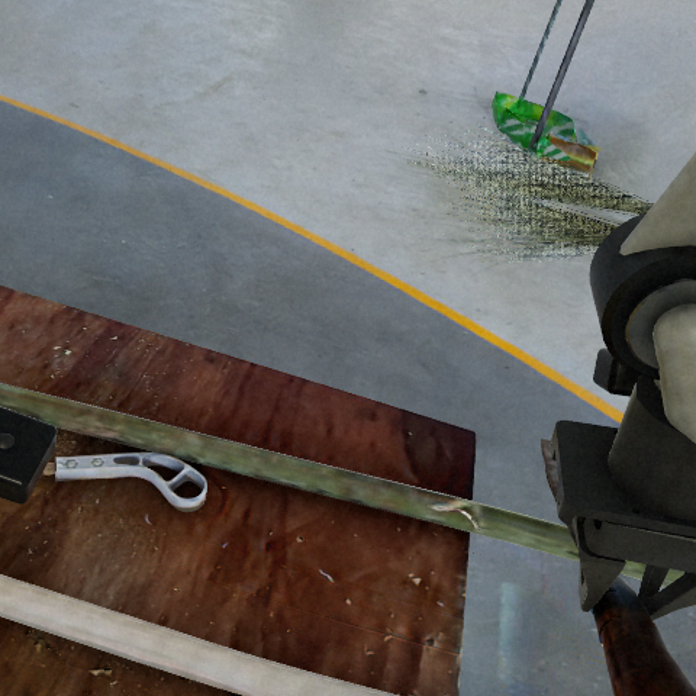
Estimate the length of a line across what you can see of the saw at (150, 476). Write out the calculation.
True size ≈ 12.3 cm
Endpoints: (66, 456), (207, 490)
Size in the image = √((207 − 66)² + (490 − 456)²) = 145 px
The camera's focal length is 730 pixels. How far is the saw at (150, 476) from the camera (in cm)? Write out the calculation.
Distance from the camera = focal length × true size ÷ size in the image = 730 × 12.3 ÷ 145 = 61.9 cm
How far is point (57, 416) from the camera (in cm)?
63.6
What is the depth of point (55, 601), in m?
0.490
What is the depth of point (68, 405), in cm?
63.9
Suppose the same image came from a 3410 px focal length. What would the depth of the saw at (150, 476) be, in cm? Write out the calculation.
Distance from the camera = focal length × true size ÷ size in the image = 3410 × 12.3 ÷ 145 = 289.3 cm
